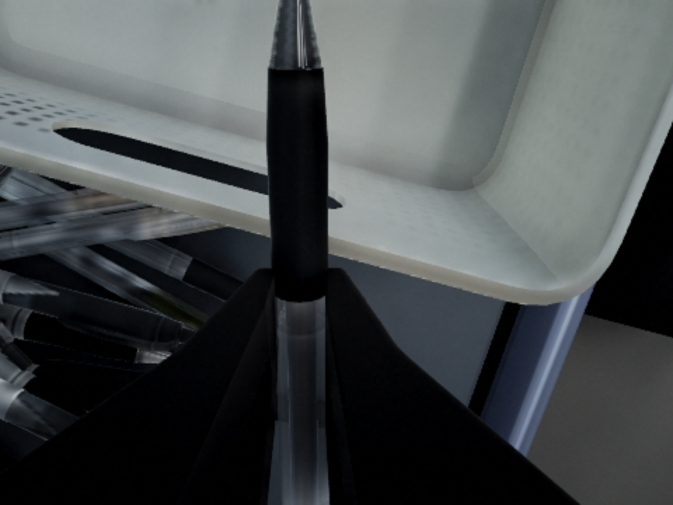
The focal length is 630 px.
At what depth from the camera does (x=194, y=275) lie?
0.703 ft

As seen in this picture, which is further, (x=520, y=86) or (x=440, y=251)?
(x=520, y=86)

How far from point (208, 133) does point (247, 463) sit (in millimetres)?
124

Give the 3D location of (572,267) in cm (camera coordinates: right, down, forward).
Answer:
(5.3, 0.3, 14.3)

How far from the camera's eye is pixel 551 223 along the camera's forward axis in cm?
15.9

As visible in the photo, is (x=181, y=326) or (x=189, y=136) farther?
(x=181, y=326)

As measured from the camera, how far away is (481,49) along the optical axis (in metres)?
0.197

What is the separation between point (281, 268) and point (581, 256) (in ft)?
0.256

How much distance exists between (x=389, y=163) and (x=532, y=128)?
0.149 feet

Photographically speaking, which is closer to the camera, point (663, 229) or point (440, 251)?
point (440, 251)

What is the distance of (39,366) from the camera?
220 millimetres

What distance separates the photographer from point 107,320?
0.210 metres

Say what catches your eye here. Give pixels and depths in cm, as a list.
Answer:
- black pen (147,333): 21.0 cm

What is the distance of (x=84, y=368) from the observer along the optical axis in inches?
8.90

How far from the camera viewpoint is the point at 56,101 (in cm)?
17.7

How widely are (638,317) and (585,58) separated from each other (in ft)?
3.464

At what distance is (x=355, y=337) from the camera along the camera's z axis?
0.073 meters

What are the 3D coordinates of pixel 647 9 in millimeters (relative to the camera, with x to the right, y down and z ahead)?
(69, -54, 142)
